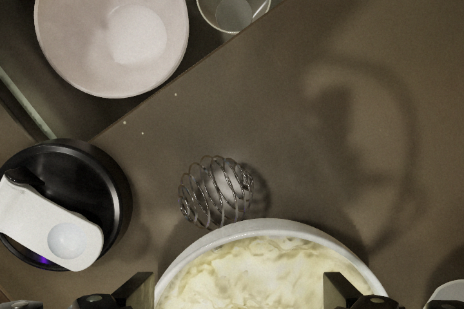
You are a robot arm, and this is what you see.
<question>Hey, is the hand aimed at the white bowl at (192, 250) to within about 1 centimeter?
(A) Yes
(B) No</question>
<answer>(B)</answer>
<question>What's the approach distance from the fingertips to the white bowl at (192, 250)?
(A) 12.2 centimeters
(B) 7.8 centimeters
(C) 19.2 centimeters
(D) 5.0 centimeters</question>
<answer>(D)</answer>
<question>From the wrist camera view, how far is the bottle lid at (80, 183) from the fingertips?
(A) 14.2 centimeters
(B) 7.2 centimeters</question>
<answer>(A)</answer>
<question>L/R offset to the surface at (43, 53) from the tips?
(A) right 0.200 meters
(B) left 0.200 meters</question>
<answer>(B)</answer>
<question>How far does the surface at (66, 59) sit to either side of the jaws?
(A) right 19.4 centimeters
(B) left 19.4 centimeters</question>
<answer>(B)</answer>
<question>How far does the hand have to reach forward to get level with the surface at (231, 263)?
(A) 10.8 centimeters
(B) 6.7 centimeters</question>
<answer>(B)</answer>
